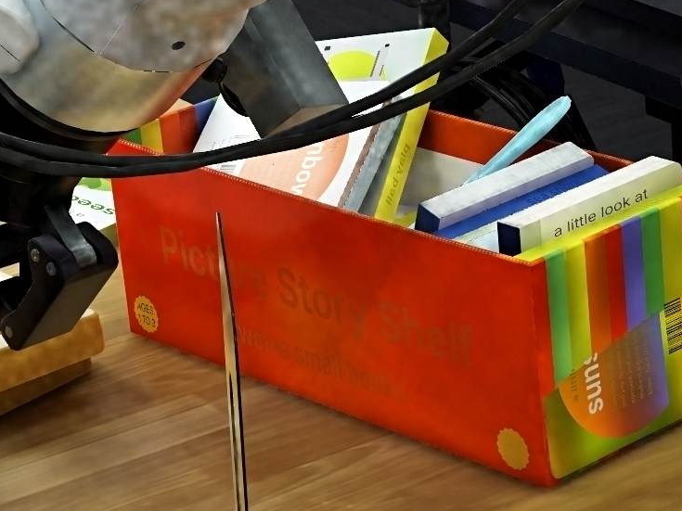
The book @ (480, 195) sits 45.6 inches from the camera.
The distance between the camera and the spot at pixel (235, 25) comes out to 40.2 inches.
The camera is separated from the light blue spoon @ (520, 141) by 48.1 inches.
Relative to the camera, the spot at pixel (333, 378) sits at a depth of 47.6 inches.
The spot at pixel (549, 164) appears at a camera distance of 46.6 inches.
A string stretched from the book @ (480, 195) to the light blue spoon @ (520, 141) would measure 2.8 inches.
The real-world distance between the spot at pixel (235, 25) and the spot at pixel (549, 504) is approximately 9.1 inches.
